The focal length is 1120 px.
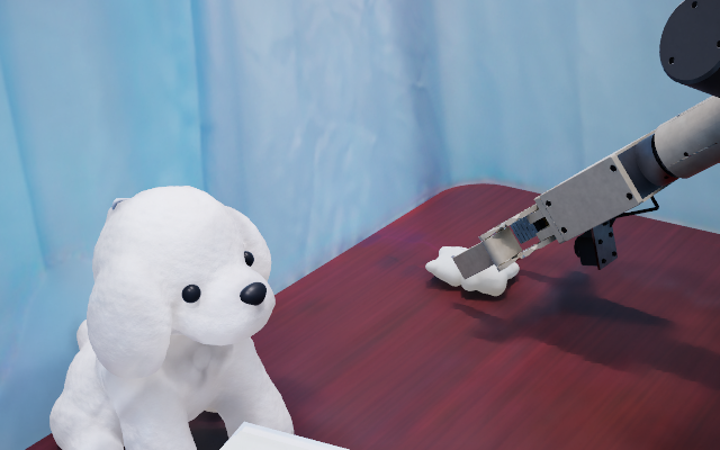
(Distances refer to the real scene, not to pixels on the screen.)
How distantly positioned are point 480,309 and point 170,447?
333mm

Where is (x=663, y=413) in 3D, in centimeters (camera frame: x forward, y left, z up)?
(78.2, -21.1, -13.1)

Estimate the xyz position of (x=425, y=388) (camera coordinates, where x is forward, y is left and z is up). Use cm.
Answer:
(82.4, -4.8, -12.0)

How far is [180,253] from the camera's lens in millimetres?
649

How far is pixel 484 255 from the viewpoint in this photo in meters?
0.897

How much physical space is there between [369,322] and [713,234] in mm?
351

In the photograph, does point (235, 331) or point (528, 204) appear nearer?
point (235, 331)

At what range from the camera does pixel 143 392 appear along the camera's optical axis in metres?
0.682

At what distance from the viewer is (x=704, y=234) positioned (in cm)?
104.3

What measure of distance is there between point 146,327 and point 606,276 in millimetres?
477

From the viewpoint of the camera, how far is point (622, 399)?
0.799 metres

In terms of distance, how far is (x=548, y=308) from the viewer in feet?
3.039

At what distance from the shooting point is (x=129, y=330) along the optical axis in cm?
63.5

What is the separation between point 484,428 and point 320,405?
120 mm

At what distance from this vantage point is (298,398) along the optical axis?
0.819 meters

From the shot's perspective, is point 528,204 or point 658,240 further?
point 528,204

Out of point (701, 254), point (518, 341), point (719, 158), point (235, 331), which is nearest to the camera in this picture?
point (235, 331)

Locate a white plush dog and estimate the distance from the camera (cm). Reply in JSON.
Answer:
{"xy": [133, 352], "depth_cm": 64.1}
